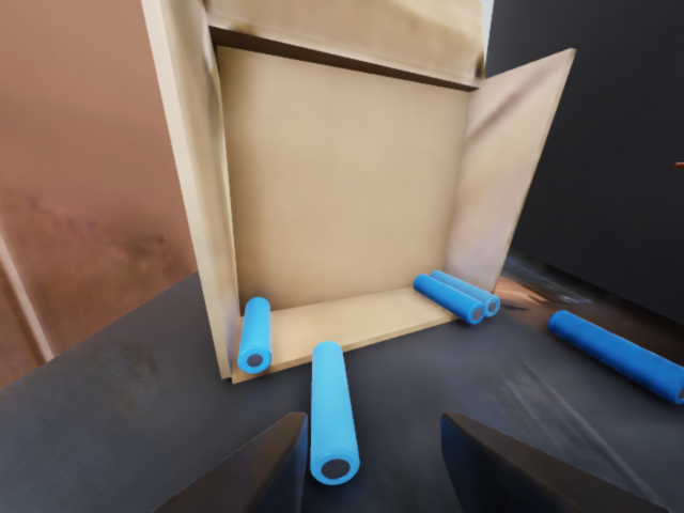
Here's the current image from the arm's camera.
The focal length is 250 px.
The spot at pixel x=45, y=401, relative to the gripper: left side or right side? Reply in plain English. Answer: From what I can see, left.
The spot at pixel x=129, y=475: how do the jaws need to move on all three axes to get there (centimetres)? Reply in plain English. Answer: Roughly 7.3 centimeters to the left, 2.3 centimeters down and 1.9 centimeters forward.
Which side of the fingers is the spot at pixel x=450, y=360 on, and how far over (centimetres)? Reply in plain English. Answer: 4.6 centimeters to the right, approximately.
